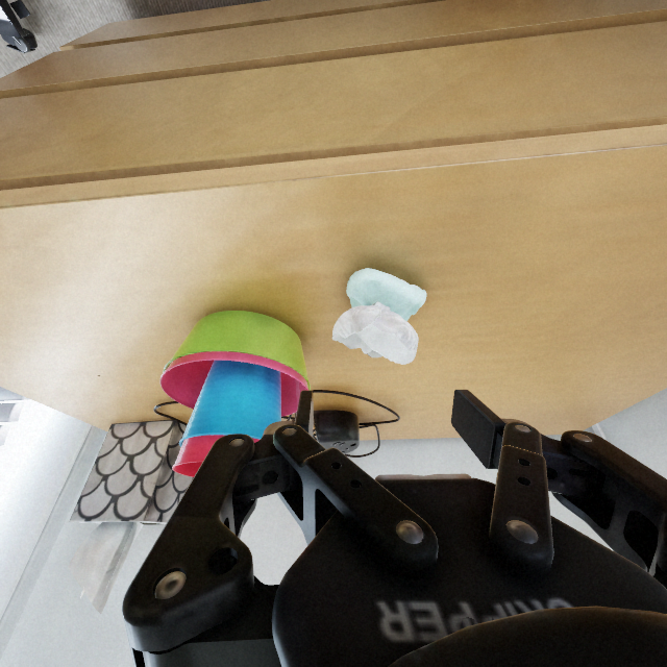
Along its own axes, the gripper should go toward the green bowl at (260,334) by 80 millimeters to the left and 24 millimeters up.
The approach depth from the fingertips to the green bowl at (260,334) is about 62 millimeters.
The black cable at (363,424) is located 301 millimeters from the end effector's fingertips.
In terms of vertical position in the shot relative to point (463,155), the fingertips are further down.
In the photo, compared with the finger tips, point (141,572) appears lower.
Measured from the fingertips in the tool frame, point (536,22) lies 188 millimeters to the right, 317 millimeters up and 208 millimeters forward.
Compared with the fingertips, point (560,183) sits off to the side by 92 millimeters to the right.
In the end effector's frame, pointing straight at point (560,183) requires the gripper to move up.
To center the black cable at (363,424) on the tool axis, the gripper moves 26 millimeters to the right and 166 millimeters down.
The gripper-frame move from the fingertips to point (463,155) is 40 millimeters to the right, 129 millimeters up and 10 millimeters forward.
